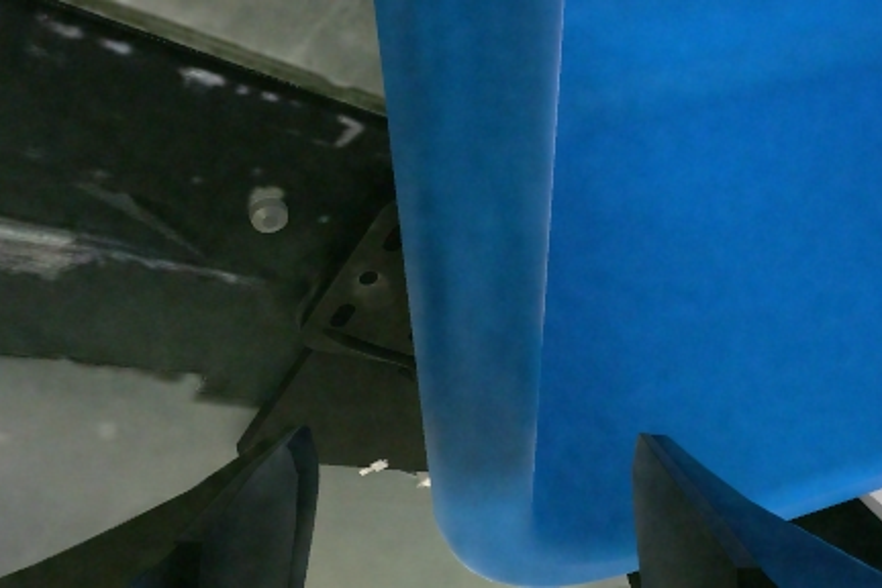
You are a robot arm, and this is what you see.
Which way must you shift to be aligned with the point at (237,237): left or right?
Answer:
left
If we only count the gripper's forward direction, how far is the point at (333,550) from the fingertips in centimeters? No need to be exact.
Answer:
11
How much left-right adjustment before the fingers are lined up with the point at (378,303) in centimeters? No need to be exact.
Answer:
3 left
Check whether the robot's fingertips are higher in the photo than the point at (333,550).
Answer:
Yes.
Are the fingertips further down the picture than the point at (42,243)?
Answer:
Yes.
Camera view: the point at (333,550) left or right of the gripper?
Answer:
left
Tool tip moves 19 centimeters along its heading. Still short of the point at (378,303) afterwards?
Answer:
No.
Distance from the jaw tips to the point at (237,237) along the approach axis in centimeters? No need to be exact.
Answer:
10
